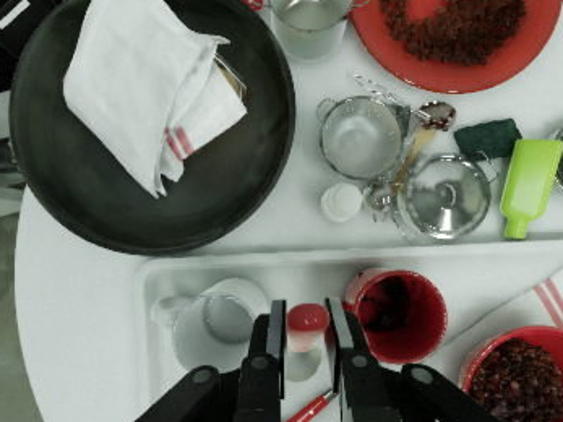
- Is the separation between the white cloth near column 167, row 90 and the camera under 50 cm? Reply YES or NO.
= YES
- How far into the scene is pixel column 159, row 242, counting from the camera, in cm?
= 36.1
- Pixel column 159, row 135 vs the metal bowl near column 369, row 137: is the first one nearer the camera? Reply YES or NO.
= YES
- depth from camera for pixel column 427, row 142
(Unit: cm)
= 38.4
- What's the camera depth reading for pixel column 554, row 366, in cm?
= 33.5
